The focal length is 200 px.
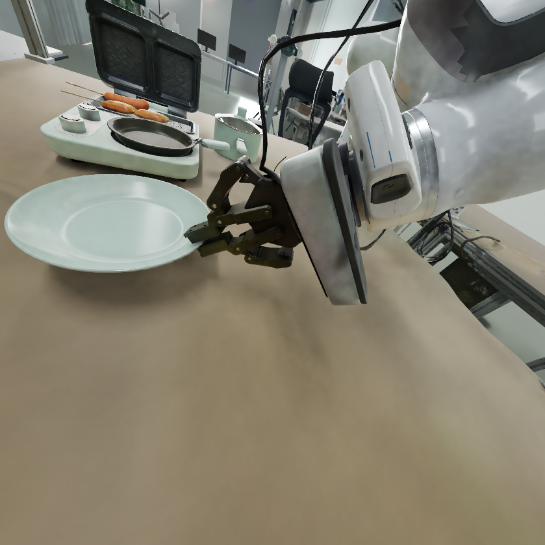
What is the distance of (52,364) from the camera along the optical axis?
19.6 cm

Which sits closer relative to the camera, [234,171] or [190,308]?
[234,171]

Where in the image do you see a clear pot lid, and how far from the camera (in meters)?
(235,121), 0.587 meters

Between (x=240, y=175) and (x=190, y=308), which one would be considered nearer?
(x=240, y=175)

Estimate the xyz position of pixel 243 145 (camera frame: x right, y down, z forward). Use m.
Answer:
(-0.082, -0.384, 0.572)

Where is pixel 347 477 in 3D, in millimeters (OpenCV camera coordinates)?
(75, 198, 202)

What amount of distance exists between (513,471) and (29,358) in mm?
555

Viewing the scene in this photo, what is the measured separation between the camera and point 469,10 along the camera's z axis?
9.9 cm

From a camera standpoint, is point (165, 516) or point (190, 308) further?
point (190, 308)

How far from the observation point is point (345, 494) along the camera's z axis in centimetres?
19.4

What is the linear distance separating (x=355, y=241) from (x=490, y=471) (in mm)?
356

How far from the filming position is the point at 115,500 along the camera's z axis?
15.8 cm

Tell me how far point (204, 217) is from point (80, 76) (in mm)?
1024

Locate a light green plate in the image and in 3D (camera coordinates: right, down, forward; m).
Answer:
(108, 238), at (-0.195, -0.044, 0.245)

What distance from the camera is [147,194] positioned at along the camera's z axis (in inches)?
12.31

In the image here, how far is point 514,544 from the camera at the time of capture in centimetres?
20.5

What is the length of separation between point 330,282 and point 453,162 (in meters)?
0.110

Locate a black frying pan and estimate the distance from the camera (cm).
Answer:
(163, 139), 47.6 cm

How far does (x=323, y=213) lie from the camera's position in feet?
0.351

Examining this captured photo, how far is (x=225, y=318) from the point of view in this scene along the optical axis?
0.898 feet
